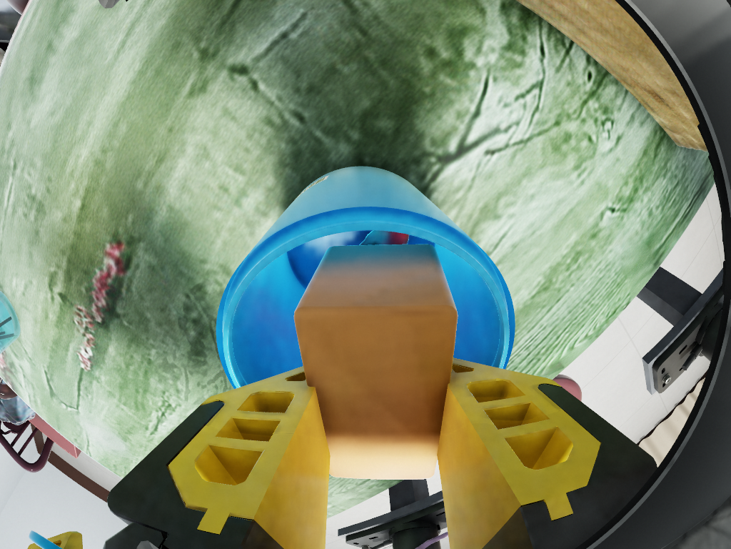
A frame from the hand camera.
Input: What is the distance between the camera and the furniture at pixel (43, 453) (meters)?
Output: 0.673 meters
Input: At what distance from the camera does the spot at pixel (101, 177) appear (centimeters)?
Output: 17.1 centimeters
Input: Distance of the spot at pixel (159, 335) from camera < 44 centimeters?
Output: yes
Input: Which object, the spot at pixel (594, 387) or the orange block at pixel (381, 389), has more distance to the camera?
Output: the spot at pixel (594, 387)
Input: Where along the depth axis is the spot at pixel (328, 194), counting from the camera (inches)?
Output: 4.1 inches
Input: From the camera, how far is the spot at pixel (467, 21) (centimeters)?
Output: 14.4 centimeters
